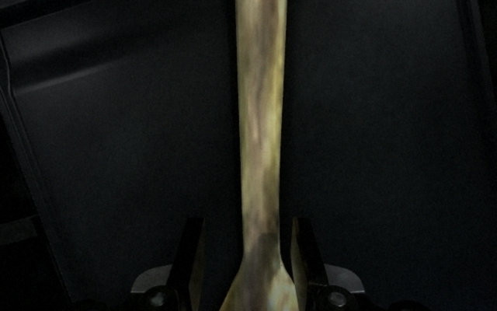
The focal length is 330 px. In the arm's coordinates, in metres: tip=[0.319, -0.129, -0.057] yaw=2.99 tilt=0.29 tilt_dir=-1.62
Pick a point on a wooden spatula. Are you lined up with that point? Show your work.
Wooden spatula: at (265, 94)
Going straight down, the gripper lands at: (249, 219)
Error right in the image ≈ 0.008 m
Error up in the image ≈ 0.061 m
Image right, in the arm's axes = (cos(yaw), sin(yaw)) = (cos(2.99), sin(2.99)) = (-0.989, 0.151)
Image up, in the arm's axes = (-sin(yaw), cos(yaw)) = (-0.151, -0.989)
Move = error right * image right + error up * image up = 0.008 * (-0.989, 0.151) + 0.061 * (-0.151, -0.989) = (-0.017, -0.059) m
New position = tip + move = (0.319, -0.129) + (-0.017, -0.059) = (0.302, -0.188) m
Distance to move = sqrt((-0.017)^2 + (-0.059)^2) = 0.061 m
Lined up (within 0.02 m)? 0.061 >= 0.02, so no
